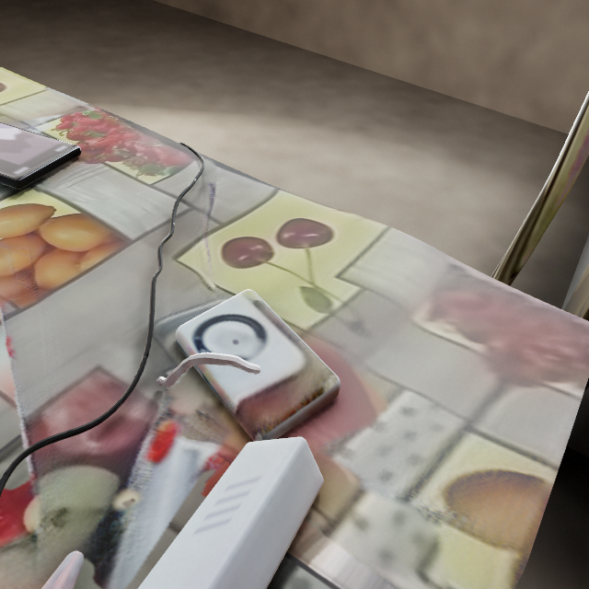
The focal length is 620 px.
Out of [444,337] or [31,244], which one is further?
[31,244]

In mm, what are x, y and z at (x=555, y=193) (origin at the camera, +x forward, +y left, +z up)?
(860, -360, 139)

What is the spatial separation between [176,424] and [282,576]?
0.339 feet

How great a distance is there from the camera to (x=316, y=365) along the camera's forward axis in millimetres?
367

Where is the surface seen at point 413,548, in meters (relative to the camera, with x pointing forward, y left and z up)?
(0.293, -0.056, -0.119)

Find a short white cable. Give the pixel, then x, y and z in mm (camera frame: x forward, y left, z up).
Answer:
[188,363], at (325, 55, -36)

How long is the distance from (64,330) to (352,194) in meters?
1.638

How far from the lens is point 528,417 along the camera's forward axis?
1.182ft

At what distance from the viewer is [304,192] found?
1.953 meters

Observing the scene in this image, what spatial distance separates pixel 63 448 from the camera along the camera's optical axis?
0.329 m

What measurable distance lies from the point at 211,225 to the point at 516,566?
0.319 meters

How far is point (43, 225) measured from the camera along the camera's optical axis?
0.477 metres

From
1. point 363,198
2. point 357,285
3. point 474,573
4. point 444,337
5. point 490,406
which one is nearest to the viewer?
point 474,573

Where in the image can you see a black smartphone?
[30, 153]

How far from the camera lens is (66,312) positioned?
0.409 m

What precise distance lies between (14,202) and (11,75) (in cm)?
26.7

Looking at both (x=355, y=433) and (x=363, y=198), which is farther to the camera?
(x=363, y=198)

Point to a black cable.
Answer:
(144, 358)

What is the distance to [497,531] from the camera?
30.1 centimetres

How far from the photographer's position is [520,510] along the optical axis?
1.019ft
